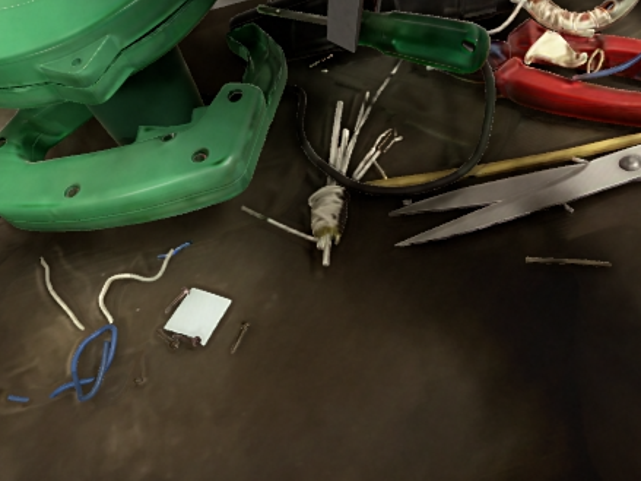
Checking: how far is the point at <270, 312> from my camera right now? Measure in cm. Round it. Format: JSON Answer: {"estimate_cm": 32}
Of the point at <88, 101> and the green fan base housing at pixel <136, 110>, which has the smaller depth? Format: JSON Answer: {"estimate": "point at <88, 101>"}
the depth at the green handled screwdriver at pixel <396, 32>? Measure in cm. Round it. Format: JSON Answer: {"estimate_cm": 33}
Does the point at <165, 142> or the point at <495, 443> sit farther from the camera? Format: JSON Answer: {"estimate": "point at <165, 142>"}
What's the depth of the point at <447, 249> in this frame? Measure in cm. Round it. Format: JSON Answer: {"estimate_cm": 31}
What's the distance from my viewpoint to the point at <265, 82>? Measure in cm. Round it. Format: JSON Answer: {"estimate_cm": 36}
Camera distance of the point at <145, 189>? Measure in cm. Round it. Format: JSON Answer: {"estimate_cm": 29}
